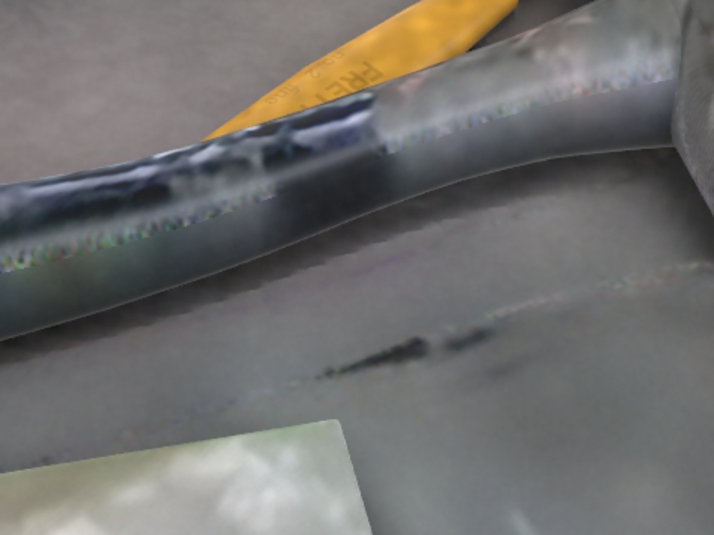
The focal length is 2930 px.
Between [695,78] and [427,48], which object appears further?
[427,48]

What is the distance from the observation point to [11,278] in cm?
46.0

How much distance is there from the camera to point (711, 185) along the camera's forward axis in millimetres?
480

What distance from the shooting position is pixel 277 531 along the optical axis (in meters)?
0.43

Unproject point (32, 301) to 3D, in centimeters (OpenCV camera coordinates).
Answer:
(-5.1, 0.5, 46.2)

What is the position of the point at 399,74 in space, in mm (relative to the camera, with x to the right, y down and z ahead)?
(7, -34, 517)

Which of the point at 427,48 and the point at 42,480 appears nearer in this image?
the point at 42,480

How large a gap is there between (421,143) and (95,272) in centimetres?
5.9

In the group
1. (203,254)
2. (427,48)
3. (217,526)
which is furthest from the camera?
(427,48)

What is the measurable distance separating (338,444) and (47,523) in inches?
1.81

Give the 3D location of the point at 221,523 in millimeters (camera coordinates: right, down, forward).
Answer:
(-20, 38, 433)

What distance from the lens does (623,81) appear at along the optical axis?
1.603 ft

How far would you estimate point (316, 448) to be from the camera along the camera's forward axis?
44.4 centimetres

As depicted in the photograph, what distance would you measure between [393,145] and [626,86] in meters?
0.04

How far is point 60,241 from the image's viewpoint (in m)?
0.46

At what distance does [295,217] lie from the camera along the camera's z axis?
475mm

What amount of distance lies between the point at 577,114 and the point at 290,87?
5.4 centimetres

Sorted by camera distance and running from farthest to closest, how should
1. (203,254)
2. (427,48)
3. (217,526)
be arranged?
(427,48) > (203,254) > (217,526)

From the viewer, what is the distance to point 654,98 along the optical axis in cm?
49.0

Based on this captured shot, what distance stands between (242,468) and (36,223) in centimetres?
5.5

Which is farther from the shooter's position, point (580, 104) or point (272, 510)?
point (580, 104)

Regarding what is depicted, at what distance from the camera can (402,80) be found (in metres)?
0.49
